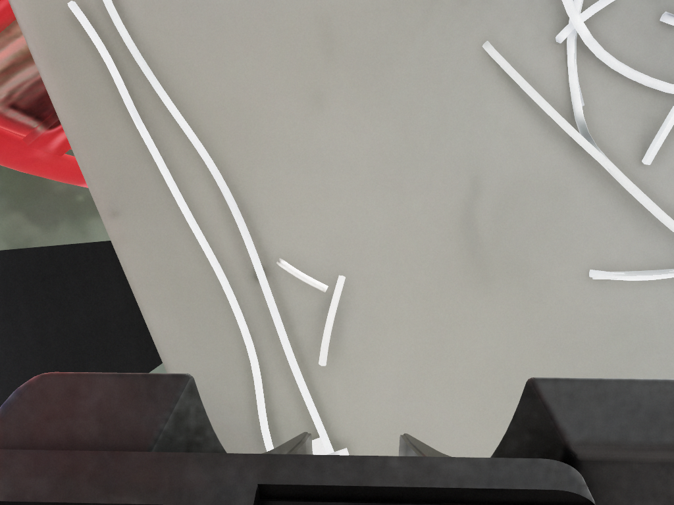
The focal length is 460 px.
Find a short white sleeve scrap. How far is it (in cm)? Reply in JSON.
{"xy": [316, 283], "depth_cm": 25.6}
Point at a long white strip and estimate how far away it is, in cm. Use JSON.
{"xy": [324, 444], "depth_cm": 25.8}
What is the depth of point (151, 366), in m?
0.487
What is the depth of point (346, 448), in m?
0.261
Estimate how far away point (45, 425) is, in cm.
4.6
